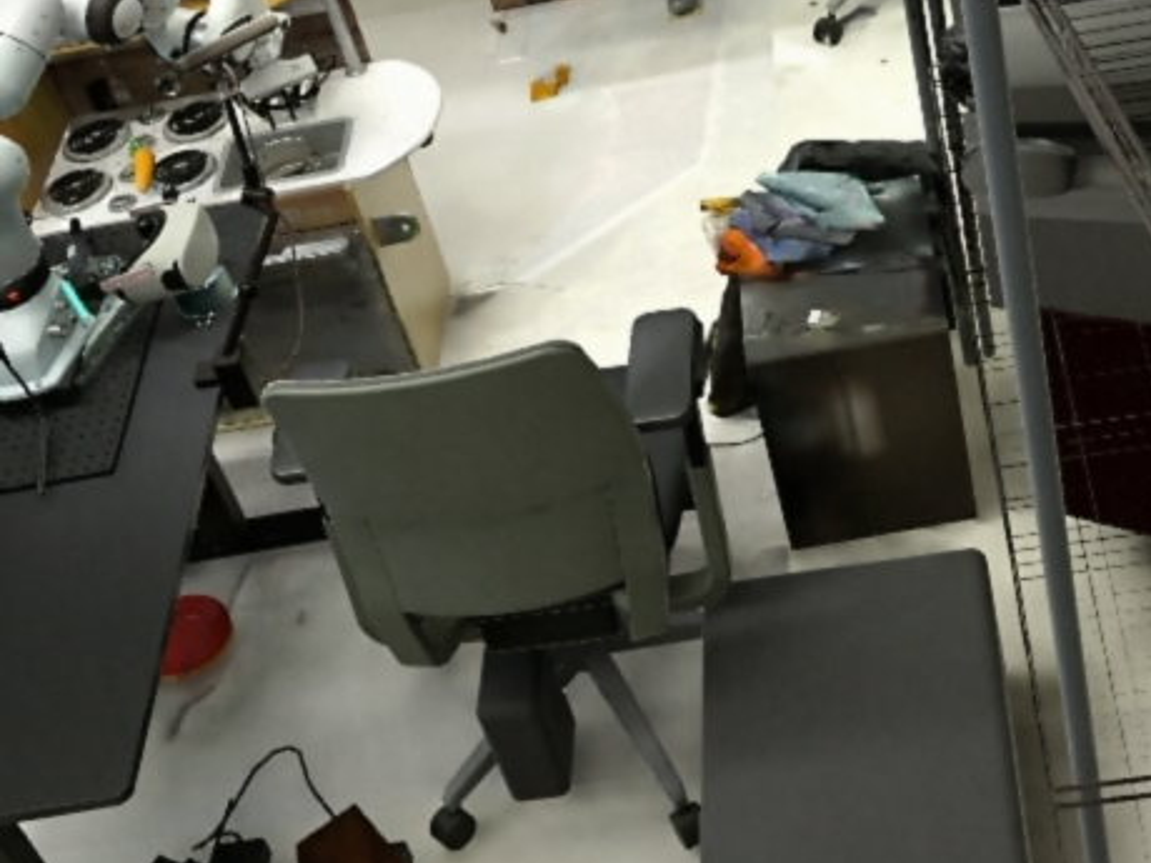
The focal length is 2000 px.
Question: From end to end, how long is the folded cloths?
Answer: 1.0 feet.

